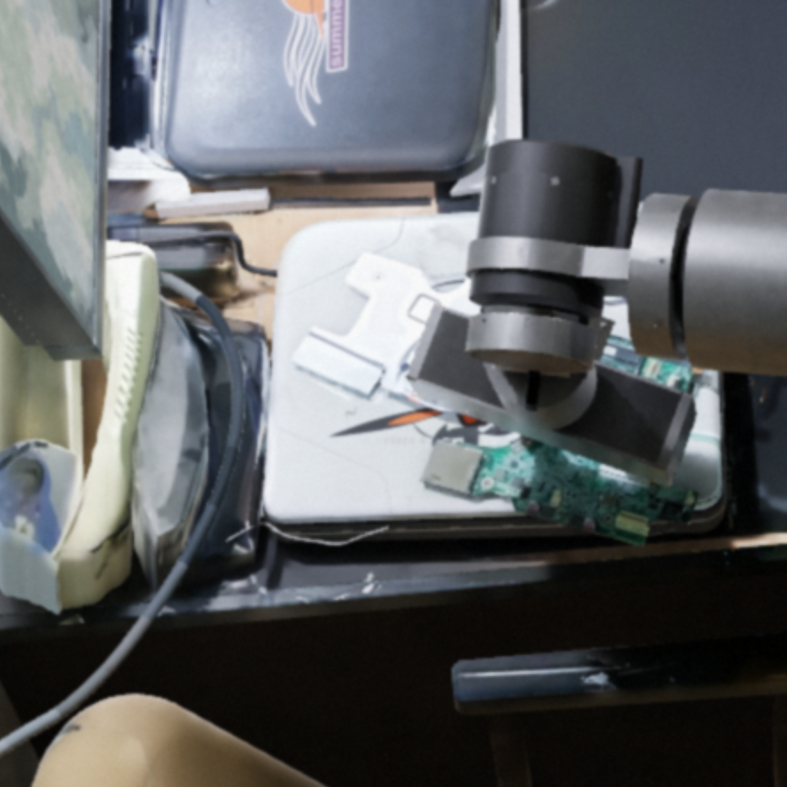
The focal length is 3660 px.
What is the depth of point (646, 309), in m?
1.730
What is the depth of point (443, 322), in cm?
192.7
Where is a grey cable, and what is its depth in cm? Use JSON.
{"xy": [18, 738], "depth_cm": 197.3}
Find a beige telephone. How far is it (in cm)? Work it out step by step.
Location: (136, 311)
Edge pixels: (89, 604), (133, 243)
Apparent size = √((133 - 89)² + (604 - 243)²) = 364 px
Physical size ≈ 21.2 cm
Distance = focal length × physical size / apparent size = 3660 × 21.2 / 364 = 213.2 cm
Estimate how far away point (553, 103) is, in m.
2.238
